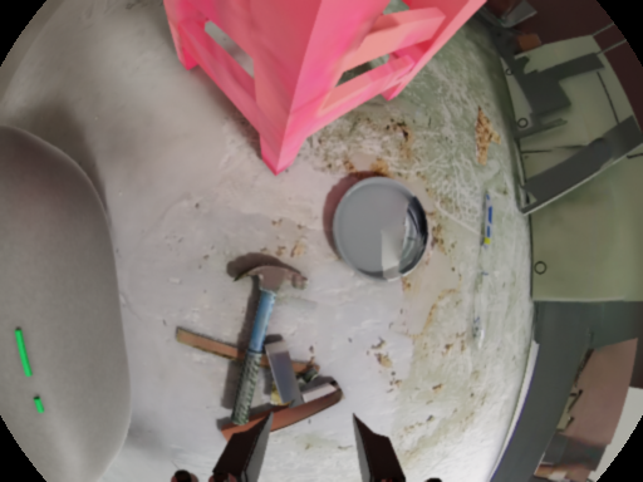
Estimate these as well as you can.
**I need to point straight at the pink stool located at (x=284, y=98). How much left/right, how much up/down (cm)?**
2.8 left; 22.9 up

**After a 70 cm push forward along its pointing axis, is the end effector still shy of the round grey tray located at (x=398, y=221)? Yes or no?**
No

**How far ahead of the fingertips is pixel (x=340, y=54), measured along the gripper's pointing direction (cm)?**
2.3

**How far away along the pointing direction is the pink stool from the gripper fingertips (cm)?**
5.9

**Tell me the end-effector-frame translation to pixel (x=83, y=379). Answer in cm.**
24.3 left; 4.4 down; 3.7 forward

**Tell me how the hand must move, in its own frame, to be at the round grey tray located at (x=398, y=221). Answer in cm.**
14.2 right; 16.0 up; 30.2 forward

